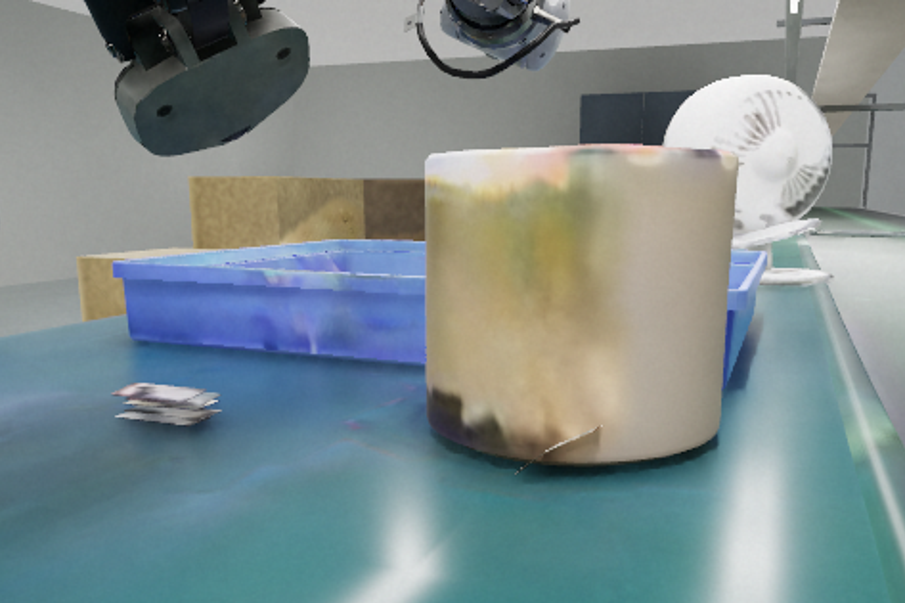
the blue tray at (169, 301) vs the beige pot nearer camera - The beige pot.
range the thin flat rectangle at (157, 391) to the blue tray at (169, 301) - 157 mm.
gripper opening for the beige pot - 98 mm.
